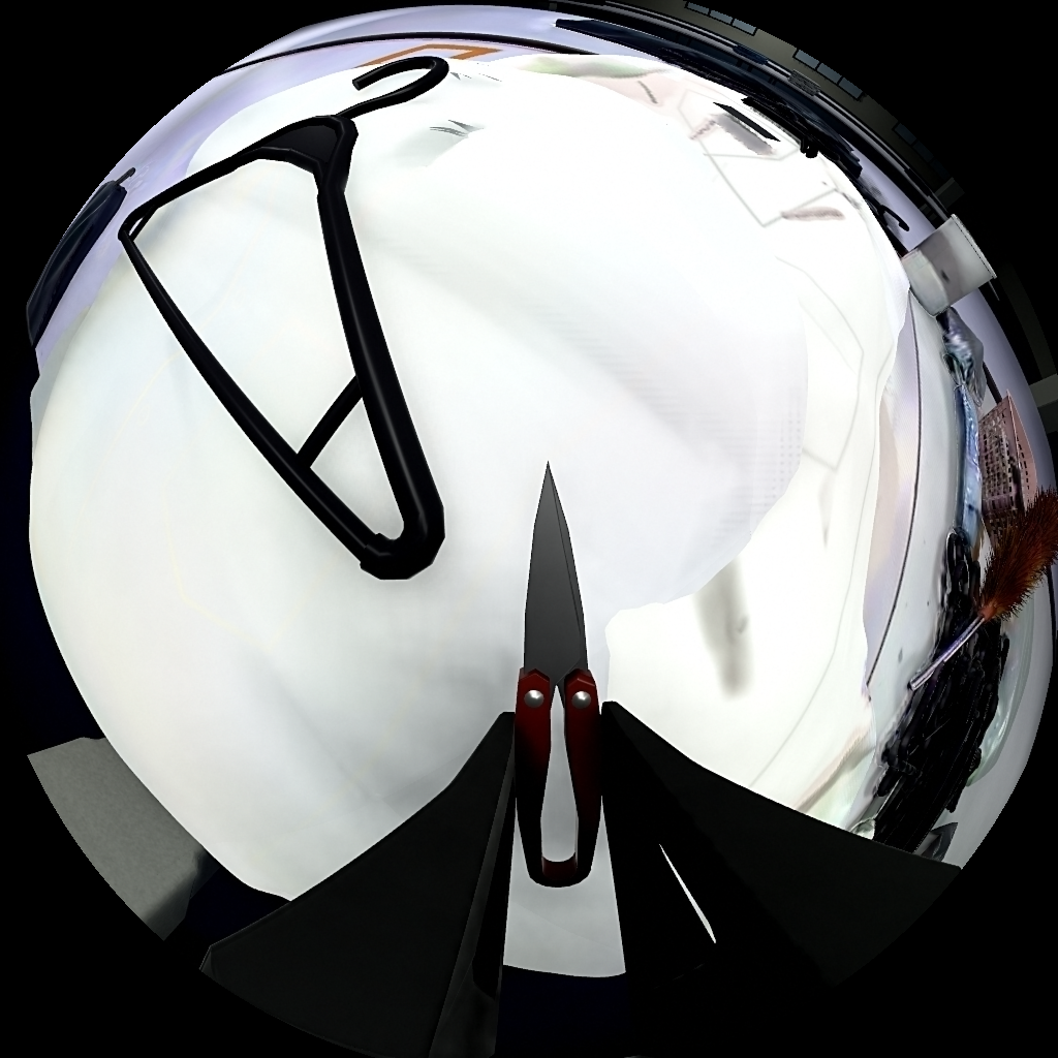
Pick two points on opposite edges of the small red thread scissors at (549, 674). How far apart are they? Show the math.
Real size ≈ 1.6 cm
Endpoints: (518, 674), (592, 674)
Apparent size = 592 - 518 = 74 px
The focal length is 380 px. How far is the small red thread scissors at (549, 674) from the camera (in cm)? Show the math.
Depth = focal length * real size / apparent size = 380 * 1.6 / 74 = 8.2 cm
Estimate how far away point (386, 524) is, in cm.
13.0
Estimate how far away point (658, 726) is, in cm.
14.8
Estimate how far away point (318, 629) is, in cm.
12.4
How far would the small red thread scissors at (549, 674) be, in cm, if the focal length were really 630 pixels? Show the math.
Depth = focal length * real size / apparent size = 630 * 1.6 / 74 = 13.6 cm
